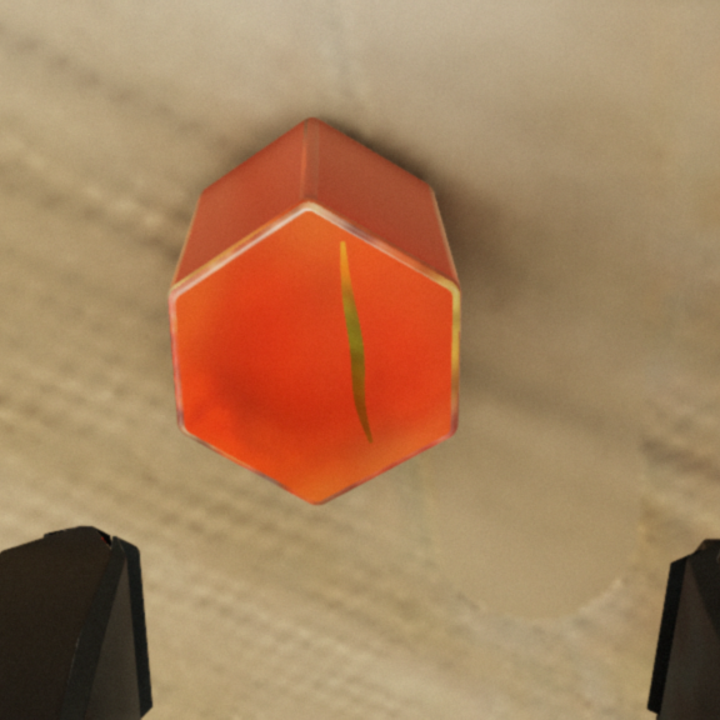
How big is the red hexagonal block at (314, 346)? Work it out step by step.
Real size ≈ 5.6 cm
Opposite edges: (314, 117), (314, 504)
Size in the image = 504 - 117 = 387 px
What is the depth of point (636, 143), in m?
0.18
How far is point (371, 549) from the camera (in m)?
0.21
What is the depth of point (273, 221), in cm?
13.9
